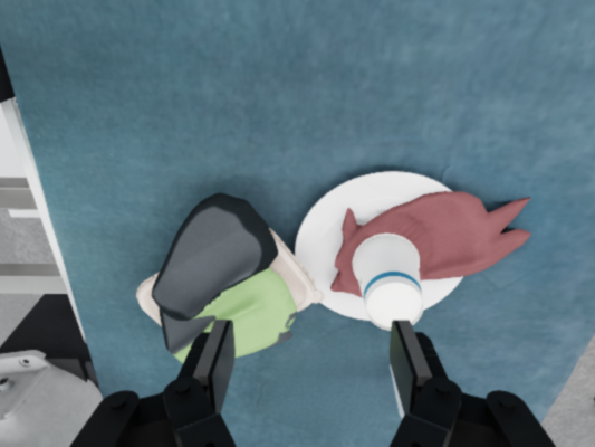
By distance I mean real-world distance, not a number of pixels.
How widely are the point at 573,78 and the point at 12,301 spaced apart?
176.3 centimetres

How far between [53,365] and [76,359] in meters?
0.04

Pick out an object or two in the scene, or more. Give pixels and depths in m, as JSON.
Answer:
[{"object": "dark red cloth", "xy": [469, 230], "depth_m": 0.439}, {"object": "white paper cup", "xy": [400, 283], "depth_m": 0.359}]

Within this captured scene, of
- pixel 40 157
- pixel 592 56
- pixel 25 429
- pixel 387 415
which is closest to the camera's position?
pixel 592 56

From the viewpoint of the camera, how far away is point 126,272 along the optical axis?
0.51 metres

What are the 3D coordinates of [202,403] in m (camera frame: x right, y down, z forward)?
(-0.029, 0.056, 0.130)

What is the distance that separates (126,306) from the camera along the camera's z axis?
1.765 ft

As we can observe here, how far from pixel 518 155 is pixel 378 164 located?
14.3cm

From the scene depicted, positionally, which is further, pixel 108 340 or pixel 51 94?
pixel 108 340

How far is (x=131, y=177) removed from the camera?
1.459 ft

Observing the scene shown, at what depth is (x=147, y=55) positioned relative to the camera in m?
0.38

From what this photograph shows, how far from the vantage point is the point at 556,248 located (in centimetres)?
47.8

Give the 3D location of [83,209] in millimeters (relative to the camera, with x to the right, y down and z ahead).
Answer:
(-235, -15, 466)

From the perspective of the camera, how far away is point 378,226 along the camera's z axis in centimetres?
43.4

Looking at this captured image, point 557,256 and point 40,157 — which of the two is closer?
point 40,157

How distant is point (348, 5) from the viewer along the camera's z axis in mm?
356

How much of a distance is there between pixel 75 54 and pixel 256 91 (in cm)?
16.4

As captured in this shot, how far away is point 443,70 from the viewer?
38.1cm
